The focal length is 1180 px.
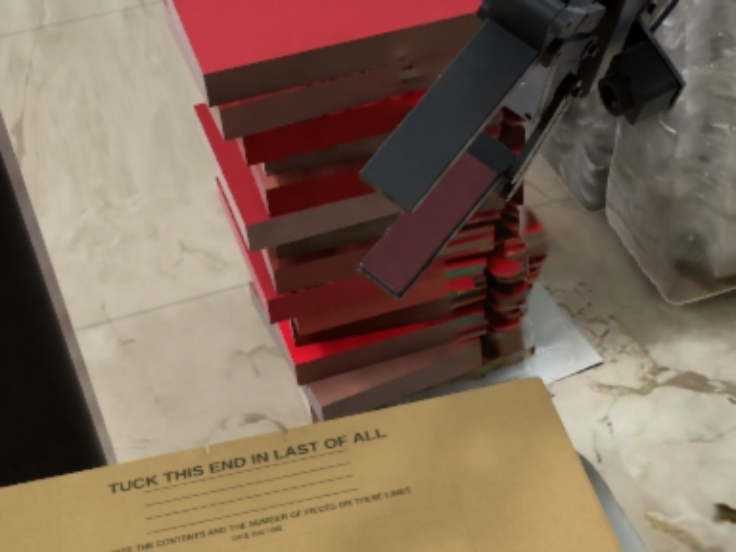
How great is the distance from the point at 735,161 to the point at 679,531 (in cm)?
46.4

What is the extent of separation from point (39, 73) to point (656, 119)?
4.063 ft

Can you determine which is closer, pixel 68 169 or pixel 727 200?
pixel 727 200

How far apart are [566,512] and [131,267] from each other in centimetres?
141.7

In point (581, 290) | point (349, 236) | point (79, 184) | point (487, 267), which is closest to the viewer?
point (349, 236)

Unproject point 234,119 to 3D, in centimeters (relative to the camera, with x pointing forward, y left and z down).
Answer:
(119.3, 13.5, -15.8)

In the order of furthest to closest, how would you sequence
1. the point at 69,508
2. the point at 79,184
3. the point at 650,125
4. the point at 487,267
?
the point at 79,184 > the point at 650,125 > the point at 487,267 > the point at 69,508

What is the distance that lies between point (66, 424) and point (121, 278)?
2.959 ft

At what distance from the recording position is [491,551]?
1.438ft

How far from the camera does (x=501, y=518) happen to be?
0.449m

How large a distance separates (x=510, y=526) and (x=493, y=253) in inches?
39.62

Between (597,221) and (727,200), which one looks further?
(597,221)

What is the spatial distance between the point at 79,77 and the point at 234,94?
1.129 m

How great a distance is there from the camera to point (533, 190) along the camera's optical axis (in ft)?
6.115

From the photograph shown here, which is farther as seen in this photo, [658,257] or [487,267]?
[658,257]

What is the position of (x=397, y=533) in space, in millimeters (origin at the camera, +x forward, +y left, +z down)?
(447, -11, 98)

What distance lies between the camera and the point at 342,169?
4.217 ft

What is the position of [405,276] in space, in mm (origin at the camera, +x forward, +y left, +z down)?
(495, -16, 0)

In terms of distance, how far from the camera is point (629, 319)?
163.5 centimetres

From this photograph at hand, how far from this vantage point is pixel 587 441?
1478 mm

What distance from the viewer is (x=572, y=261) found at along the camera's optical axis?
68.19 inches

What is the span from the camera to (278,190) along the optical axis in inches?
50.15

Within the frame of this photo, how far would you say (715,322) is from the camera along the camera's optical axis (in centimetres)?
161.7
